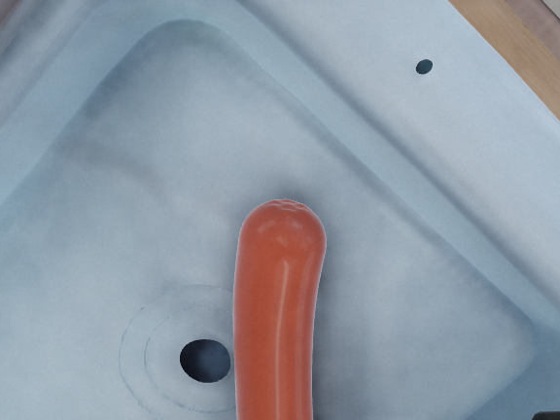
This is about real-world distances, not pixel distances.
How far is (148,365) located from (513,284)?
4.93 inches

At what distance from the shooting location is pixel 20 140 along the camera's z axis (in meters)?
0.150

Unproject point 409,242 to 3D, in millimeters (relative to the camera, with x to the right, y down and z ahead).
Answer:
(43, 11, 201)

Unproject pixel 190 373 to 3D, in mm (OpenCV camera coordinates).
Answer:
(-37, 67, 242)

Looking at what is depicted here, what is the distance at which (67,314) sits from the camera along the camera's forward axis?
0.203 m

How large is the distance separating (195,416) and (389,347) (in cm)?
7.5

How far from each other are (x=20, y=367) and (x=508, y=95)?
0.592 ft

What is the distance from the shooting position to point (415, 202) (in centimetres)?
17.6

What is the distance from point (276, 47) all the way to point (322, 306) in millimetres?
100

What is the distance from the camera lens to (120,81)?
0.179 m

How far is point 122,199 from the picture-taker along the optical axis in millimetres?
192

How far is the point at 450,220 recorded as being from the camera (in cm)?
16.0

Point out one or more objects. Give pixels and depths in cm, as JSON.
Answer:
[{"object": "red sausage", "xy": [289, 297], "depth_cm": 17.5}]

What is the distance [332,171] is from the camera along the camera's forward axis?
19.2 centimetres

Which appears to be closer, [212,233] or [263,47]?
[263,47]

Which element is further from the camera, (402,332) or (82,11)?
(402,332)

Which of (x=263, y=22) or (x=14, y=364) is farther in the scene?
(x=14, y=364)

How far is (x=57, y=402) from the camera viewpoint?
213 millimetres
